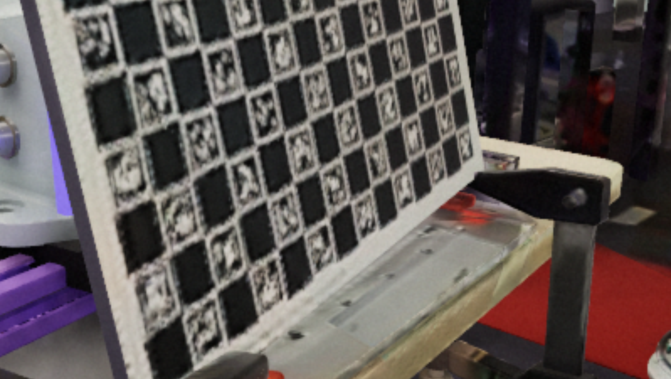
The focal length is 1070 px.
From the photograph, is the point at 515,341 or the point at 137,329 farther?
the point at 515,341

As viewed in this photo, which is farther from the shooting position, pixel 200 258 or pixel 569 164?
pixel 569 164

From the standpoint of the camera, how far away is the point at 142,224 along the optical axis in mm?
342

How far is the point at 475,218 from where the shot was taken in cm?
58.2

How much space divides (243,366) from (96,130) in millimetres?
89

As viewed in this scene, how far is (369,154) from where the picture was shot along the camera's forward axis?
47.3 centimetres

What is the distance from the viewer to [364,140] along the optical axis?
469 mm

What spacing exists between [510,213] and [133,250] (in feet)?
0.988

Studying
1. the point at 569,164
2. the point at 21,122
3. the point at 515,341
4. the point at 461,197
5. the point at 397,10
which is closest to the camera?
the point at 21,122

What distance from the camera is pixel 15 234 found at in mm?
424

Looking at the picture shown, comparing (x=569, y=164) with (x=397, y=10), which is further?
(x=569, y=164)

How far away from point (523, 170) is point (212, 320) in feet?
0.800

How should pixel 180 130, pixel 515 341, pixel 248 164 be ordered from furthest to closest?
pixel 515 341, pixel 248 164, pixel 180 130

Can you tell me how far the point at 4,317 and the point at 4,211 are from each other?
52mm

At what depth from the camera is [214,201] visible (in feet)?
1.229

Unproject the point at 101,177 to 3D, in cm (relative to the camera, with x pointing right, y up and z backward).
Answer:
(-7.0, 0.4, -32.7)

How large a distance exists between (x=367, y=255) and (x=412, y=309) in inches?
1.20

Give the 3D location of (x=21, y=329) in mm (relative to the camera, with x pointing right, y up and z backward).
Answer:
(-116, -52, -411)

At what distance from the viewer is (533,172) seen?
0.558 m

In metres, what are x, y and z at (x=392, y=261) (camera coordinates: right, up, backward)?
(0.028, -0.035, -0.515)

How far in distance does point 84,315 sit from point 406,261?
0.506 ft

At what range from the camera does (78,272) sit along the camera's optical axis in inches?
16.63

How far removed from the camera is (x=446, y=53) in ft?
1.806
